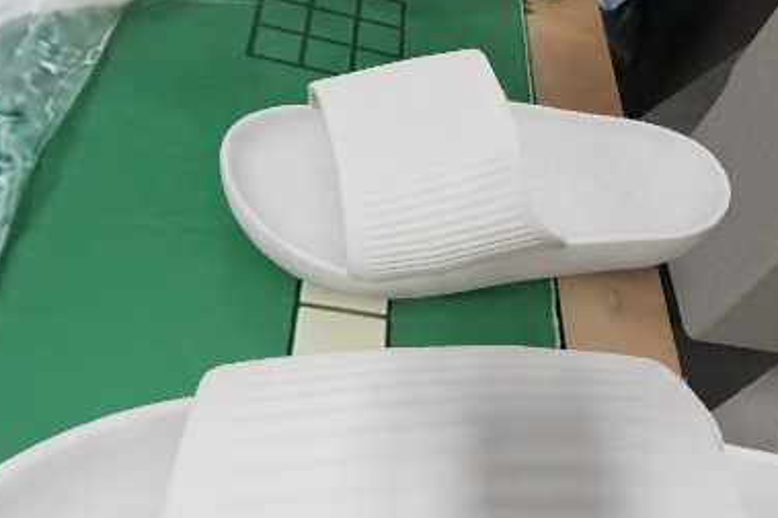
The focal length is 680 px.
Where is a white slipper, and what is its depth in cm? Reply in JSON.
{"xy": [425, 183], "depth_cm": 27.2}
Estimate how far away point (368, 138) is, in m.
0.279
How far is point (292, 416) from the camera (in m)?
0.100
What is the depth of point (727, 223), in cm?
50.3
